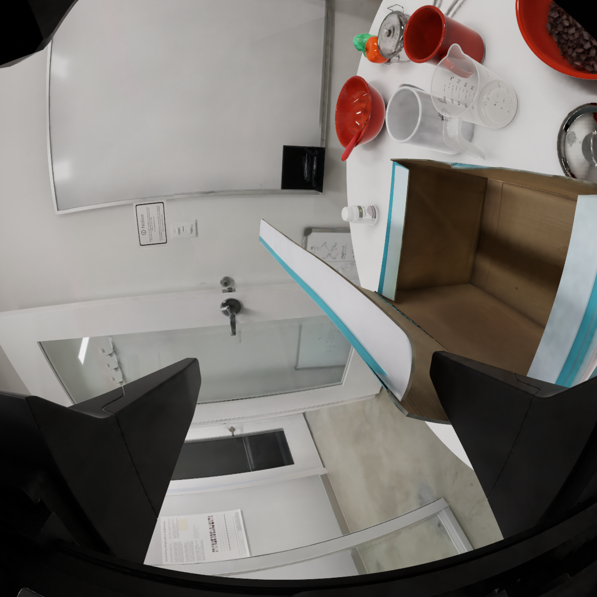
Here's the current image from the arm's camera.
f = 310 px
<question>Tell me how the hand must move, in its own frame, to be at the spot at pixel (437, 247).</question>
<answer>17.2 cm right; 2.7 cm up; 25.0 cm forward</answer>
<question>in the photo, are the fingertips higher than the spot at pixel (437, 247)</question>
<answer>no</answer>
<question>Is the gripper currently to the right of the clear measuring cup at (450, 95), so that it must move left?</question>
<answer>no</answer>
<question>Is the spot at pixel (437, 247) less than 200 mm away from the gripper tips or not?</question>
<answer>no</answer>
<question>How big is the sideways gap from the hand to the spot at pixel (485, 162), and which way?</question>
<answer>24.9 cm right</answer>
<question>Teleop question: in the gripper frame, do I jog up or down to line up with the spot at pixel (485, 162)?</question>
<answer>up</answer>
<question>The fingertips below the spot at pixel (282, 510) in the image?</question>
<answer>no</answer>
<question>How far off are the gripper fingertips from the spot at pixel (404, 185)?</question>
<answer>around 23.5 cm</answer>
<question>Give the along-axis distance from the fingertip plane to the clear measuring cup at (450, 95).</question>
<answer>around 25.3 cm</answer>
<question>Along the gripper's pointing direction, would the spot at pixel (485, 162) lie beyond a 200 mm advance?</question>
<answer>yes</answer>
